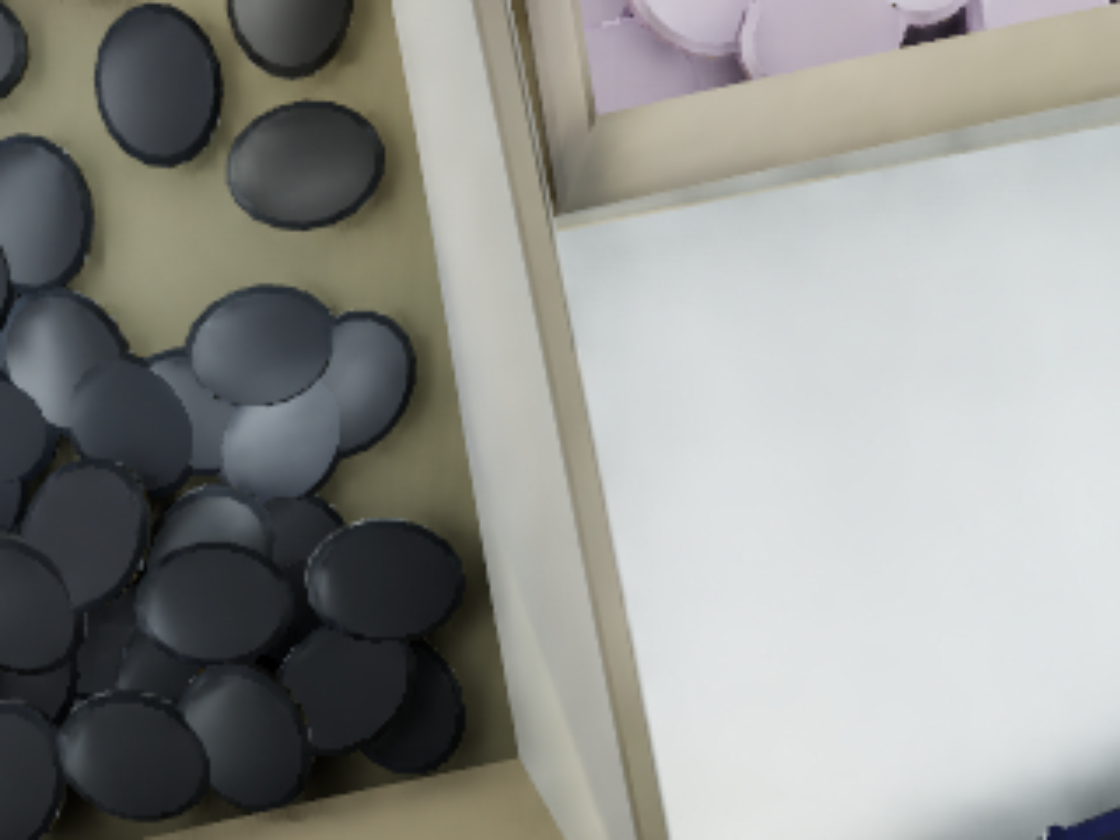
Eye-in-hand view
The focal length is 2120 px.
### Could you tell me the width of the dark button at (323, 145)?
around 1.2 centimetres

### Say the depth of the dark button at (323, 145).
around 16.8 centimetres

